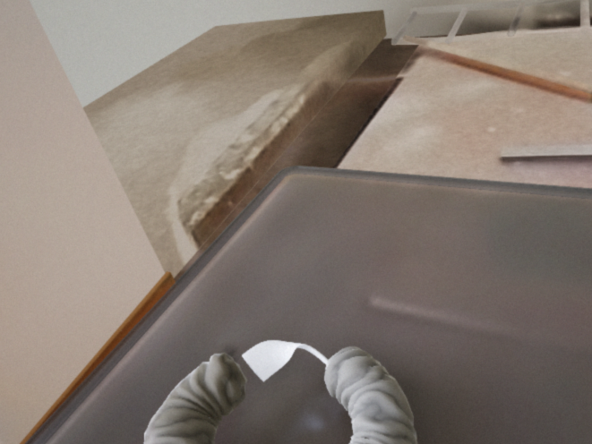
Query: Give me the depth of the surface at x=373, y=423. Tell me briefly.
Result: 12.6 cm.
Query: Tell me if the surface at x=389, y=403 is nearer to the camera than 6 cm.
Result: No
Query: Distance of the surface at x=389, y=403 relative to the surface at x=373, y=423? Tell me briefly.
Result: That's roughly 0.8 cm.
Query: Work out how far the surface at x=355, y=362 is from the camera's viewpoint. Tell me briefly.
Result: The depth is 14.4 cm.
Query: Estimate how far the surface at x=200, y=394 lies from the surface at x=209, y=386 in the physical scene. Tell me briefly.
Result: Close to 0.3 cm.
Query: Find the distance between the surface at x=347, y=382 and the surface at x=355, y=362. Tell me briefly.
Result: My estimate is 0.6 cm.
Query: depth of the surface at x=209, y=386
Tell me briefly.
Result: Close to 14.3 cm.
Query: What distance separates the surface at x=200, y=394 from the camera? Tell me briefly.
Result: 14.2 cm or so.
